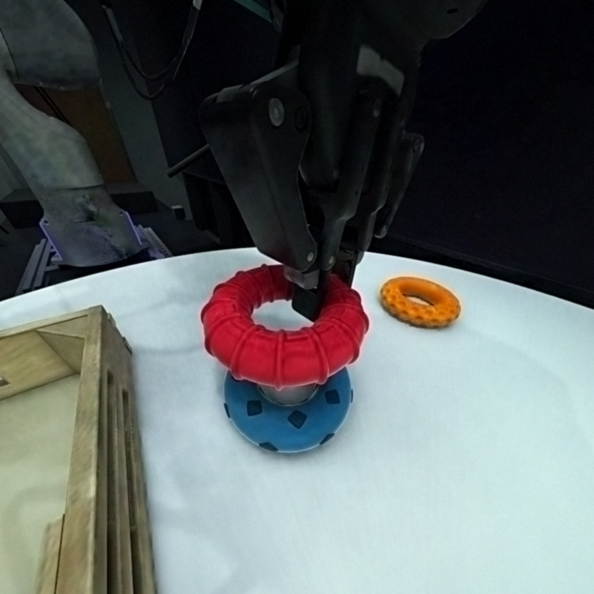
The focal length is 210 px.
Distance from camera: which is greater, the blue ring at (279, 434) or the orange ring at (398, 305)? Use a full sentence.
Of the blue ring at (279, 434) and the orange ring at (398, 305), the more remote from the camera is the orange ring.
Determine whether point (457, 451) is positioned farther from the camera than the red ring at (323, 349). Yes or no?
yes
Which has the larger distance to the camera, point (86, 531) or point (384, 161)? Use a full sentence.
Of point (86, 531) and point (384, 161), the more distant from the viewpoint is point (384, 161).
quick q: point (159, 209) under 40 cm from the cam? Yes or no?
no
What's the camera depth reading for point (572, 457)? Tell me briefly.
Point (572, 457) is at a depth of 14.7 cm.
